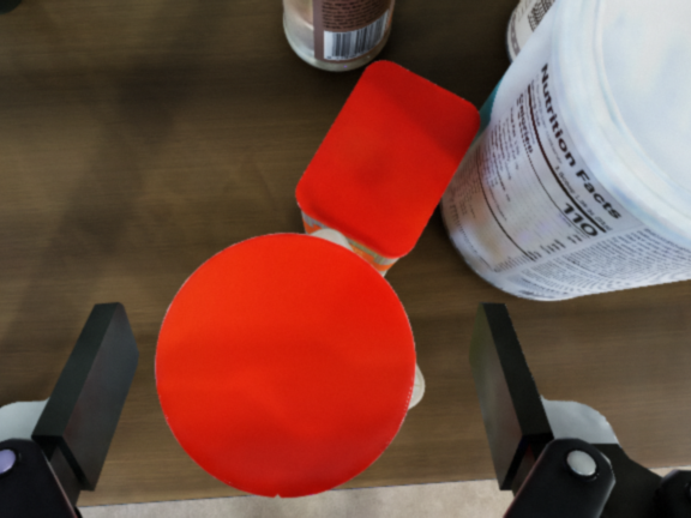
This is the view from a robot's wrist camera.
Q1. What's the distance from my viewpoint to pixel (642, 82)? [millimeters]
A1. 130 mm

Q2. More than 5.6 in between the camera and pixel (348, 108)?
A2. yes

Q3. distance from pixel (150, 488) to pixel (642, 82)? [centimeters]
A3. 24.7 cm

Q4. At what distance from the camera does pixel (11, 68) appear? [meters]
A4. 0.269 m

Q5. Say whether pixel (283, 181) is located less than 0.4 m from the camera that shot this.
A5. yes

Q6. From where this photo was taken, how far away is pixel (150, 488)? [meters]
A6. 0.243 m

